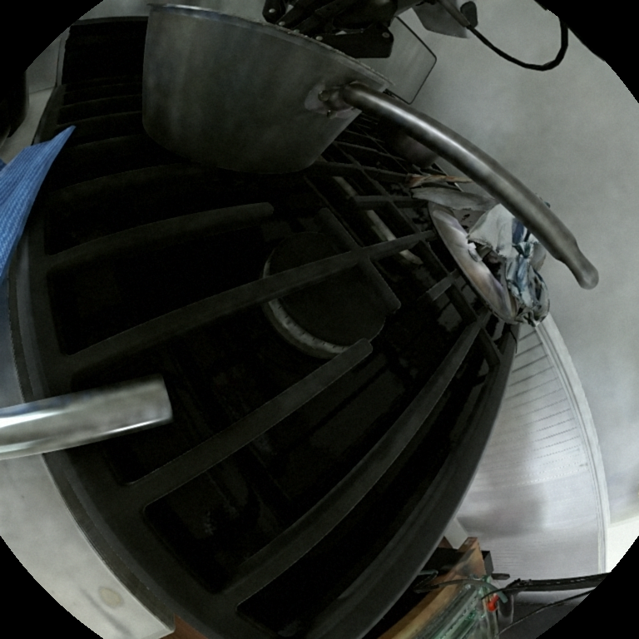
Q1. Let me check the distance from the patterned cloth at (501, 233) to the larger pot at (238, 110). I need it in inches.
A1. 10.7

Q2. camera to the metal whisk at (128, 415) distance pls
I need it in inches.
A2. 2.3

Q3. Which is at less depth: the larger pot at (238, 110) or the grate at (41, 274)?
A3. grate

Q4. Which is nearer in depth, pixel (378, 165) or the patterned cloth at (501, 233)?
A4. patterned cloth at (501, 233)

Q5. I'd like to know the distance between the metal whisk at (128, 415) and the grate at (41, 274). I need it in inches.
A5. 3.1

